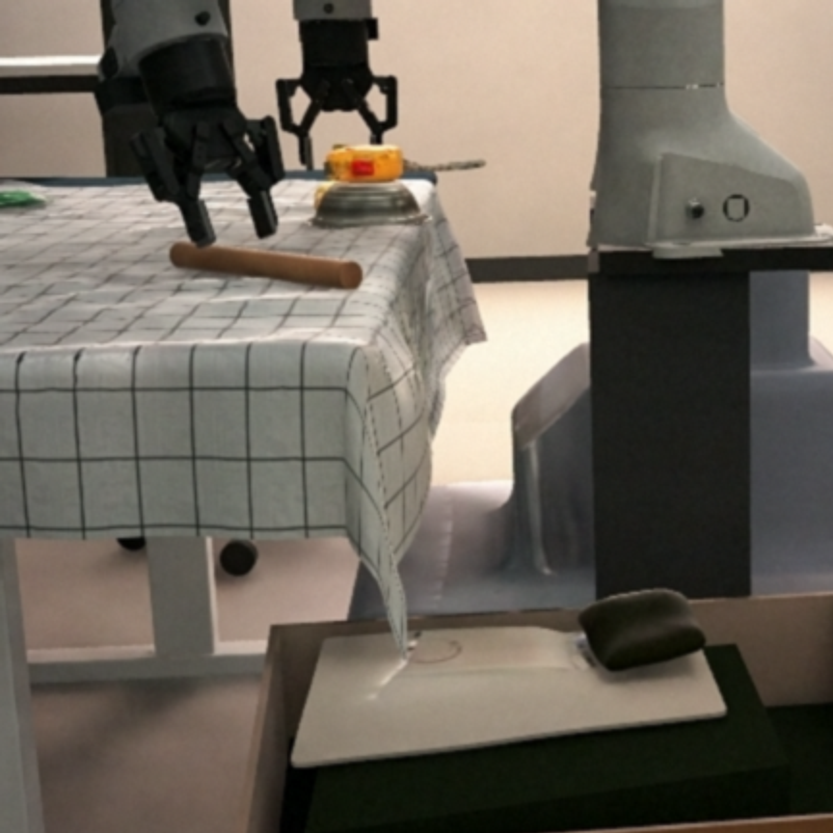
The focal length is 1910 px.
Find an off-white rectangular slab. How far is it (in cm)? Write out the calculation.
Pixel: (411, 710)
Opposite edges: (306, 703), (705, 660)
Size in the image = √((705 − 306)² + (703 − 660)²) = 401 px
Actual size ≈ 27.0 cm
Depth = focal length × actual size ÷ size in the image = 1910 × 27.0 ÷ 401 = 128.6 cm
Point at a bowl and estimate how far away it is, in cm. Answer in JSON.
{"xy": [336, 211], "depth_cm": 198.5}
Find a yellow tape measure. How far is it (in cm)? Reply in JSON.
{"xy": [390, 162], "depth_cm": 200.0}
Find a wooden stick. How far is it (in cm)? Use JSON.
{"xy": [321, 278], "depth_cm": 156.0}
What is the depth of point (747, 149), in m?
1.648
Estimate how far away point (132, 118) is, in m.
3.278
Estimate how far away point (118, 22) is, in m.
1.627
